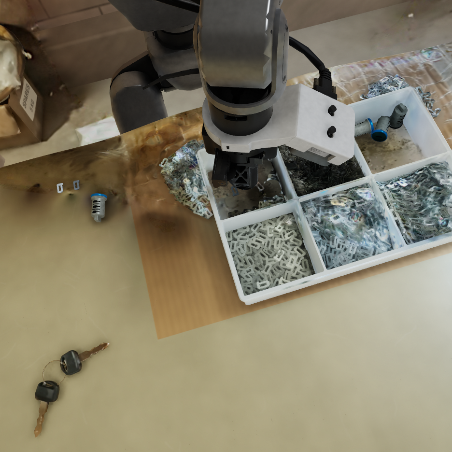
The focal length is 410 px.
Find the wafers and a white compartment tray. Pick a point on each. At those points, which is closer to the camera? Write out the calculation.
Wafers: pixel (263, 251), depth: about 39.3 cm
White compartment tray: pixel (405, 155), depth: about 43.6 cm
Compare the depths: 39.3 < 43.6
Closer to the camera: wafers
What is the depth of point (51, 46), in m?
1.606
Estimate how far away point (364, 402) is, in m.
0.355
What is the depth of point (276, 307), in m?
0.391
